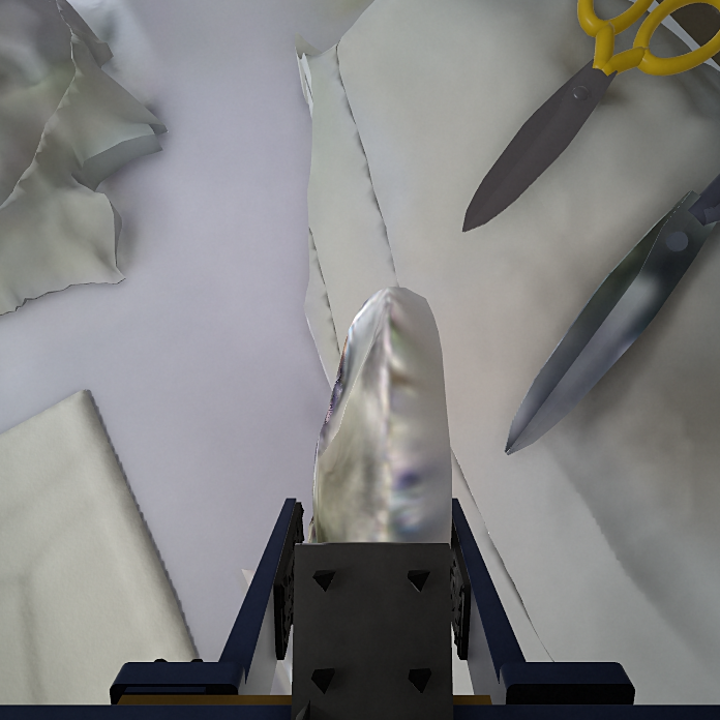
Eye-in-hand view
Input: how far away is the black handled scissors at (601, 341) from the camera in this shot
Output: Maybe 29.4 cm.
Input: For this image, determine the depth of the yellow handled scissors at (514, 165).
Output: It's about 30.9 cm away.
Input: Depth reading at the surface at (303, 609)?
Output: The surface at (303, 609) sits about 9.8 cm away.
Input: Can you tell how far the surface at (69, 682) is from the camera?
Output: Maybe 40.7 cm.
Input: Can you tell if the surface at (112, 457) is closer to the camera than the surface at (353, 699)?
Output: no
